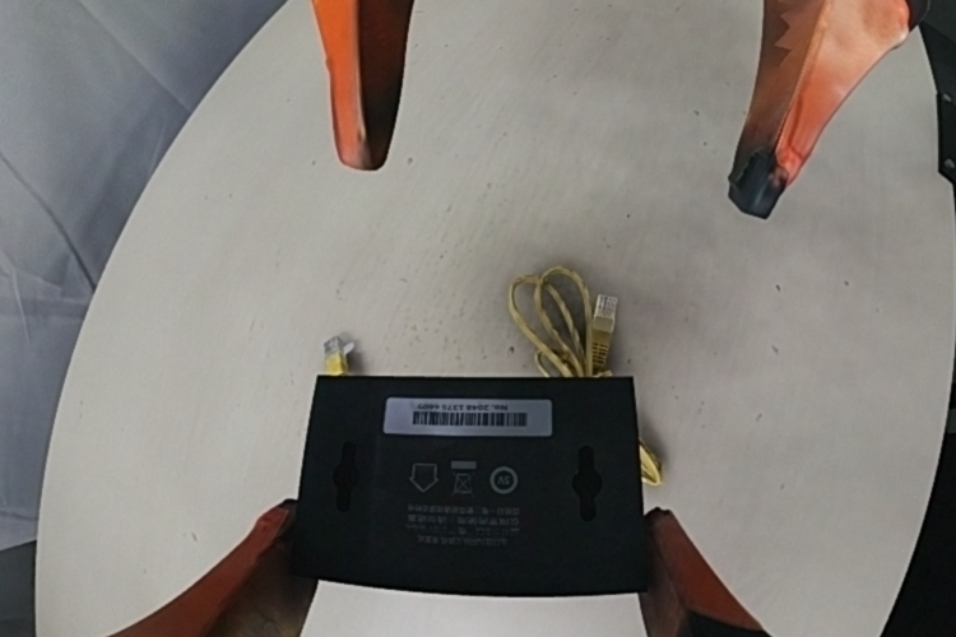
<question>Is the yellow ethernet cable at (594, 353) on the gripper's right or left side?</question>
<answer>right</answer>
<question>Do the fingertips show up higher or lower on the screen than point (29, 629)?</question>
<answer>higher</answer>
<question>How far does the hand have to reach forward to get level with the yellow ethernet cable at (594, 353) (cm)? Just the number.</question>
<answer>13.1</answer>
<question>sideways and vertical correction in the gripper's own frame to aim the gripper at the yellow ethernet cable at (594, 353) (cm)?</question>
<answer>4.9 to the right; 1.6 down</answer>
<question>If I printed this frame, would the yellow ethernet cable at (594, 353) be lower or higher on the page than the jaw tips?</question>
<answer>higher</answer>
